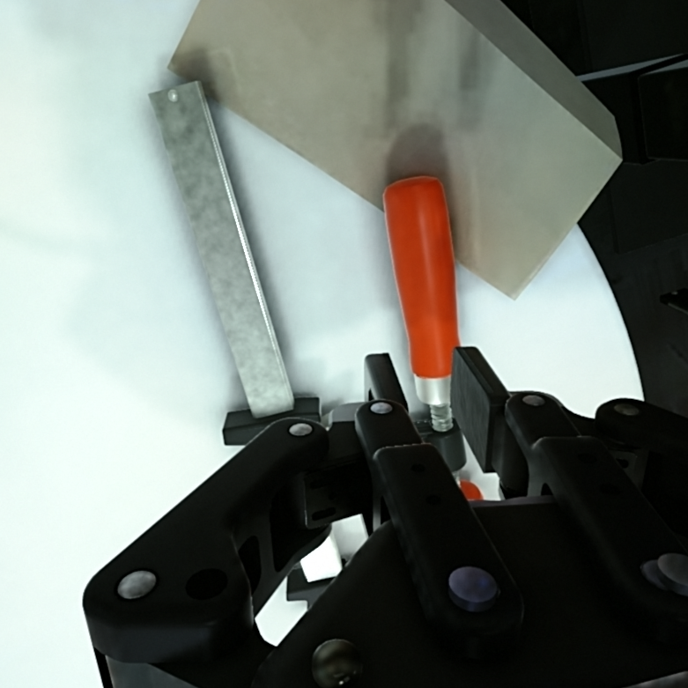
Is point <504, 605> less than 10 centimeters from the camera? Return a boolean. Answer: true
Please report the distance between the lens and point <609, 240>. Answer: 100.2 centimeters
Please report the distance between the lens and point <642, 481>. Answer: 12.4 centimeters
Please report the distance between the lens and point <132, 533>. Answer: 27.2 centimeters
